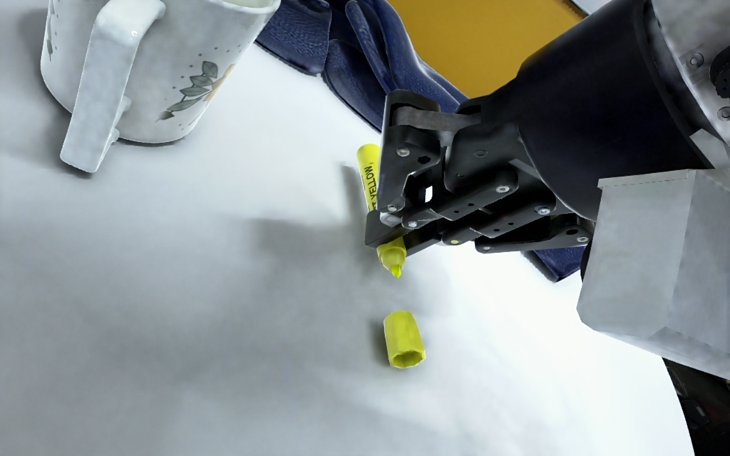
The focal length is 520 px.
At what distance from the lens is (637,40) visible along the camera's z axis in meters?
0.153

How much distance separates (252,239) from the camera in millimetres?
262

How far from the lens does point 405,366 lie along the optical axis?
0.259 m

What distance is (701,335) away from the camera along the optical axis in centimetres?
10.7

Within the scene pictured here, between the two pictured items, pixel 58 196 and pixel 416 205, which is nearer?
pixel 58 196

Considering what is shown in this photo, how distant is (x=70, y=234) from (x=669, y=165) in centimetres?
21.6

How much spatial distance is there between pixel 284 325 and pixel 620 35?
0.174 metres

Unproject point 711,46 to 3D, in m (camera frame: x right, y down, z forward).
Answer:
(0.089, -0.047, 0.132)

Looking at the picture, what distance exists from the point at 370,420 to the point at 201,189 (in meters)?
0.140

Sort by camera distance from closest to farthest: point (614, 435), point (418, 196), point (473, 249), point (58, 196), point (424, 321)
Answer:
point (58, 196) < point (418, 196) < point (424, 321) < point (614, 435) < point (473, 249)

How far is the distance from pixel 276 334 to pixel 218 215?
7.0 centimetres

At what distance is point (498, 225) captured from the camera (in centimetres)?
24.3

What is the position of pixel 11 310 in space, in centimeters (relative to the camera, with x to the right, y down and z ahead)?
(-11.8, 2.8, 17.3)

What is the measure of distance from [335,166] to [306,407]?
184mm

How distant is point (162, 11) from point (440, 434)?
8.73 inches

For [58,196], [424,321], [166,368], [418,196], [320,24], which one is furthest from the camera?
[320,24]

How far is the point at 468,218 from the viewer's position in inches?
10.15

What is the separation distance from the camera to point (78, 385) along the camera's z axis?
16.9 centimetres

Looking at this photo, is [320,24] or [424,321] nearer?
[424,321]

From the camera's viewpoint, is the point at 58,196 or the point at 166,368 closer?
the point at 166,368

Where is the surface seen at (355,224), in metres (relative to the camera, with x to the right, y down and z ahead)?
(-0.006, -0.002, 0.323)

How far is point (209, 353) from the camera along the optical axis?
205 mm

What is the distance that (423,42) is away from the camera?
5.512 ft
